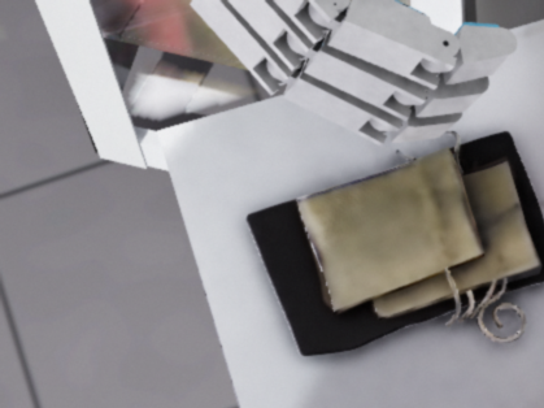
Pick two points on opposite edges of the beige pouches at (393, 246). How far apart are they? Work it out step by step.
True size: about 8.3 cm
Endpoints: (322, 272), (473, 219)
Apparent size = sqrt((473 - 322)^2 + (272 - 219)^2) = 160 px
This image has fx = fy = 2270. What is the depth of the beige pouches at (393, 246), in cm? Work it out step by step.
Distance from the camera = focal length * true size / apparent size = 2270 * 8.3 / 160 = 117.8 cm
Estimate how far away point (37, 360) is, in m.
2.155
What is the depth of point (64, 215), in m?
2.214
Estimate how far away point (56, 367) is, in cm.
215.2
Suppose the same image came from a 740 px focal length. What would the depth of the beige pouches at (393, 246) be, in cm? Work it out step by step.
Distance from the camera = focal length * true size / apparent size = 740 * 8.3 / 160 = 38.4 cm
